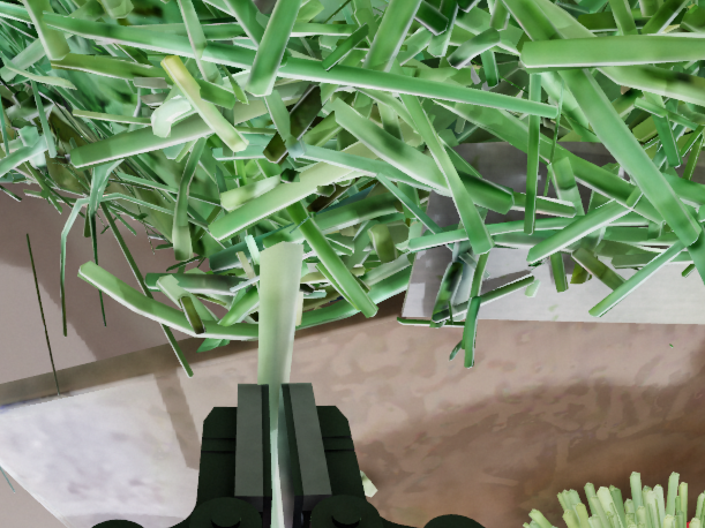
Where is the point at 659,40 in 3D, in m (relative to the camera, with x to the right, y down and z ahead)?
(0.071, -0.050, 0.148)

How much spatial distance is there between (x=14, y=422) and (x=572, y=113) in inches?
10.06

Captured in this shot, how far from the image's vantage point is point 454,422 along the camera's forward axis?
297mm

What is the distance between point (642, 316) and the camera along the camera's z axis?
247mm

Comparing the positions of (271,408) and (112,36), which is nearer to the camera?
(271,408)

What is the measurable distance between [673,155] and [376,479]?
0.694 feet

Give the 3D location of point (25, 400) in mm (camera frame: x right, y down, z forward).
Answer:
(-137, 59, 274)

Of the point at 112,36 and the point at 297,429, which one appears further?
the point at 112,36

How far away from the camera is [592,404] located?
0.30m

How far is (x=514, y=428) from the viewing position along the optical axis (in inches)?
11.97

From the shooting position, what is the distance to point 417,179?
0.20 metres

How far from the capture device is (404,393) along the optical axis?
282 millimetres

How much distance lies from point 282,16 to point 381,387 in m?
0.16

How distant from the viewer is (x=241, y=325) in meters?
0.26

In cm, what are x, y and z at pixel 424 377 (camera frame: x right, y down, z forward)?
(2.9, 4.4, 27.7)

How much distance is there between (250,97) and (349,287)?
0.07 meters

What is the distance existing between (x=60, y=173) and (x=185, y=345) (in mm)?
139

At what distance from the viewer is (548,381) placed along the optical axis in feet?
0.93

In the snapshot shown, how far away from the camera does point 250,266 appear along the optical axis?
242mm

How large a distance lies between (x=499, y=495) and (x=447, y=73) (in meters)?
0.23
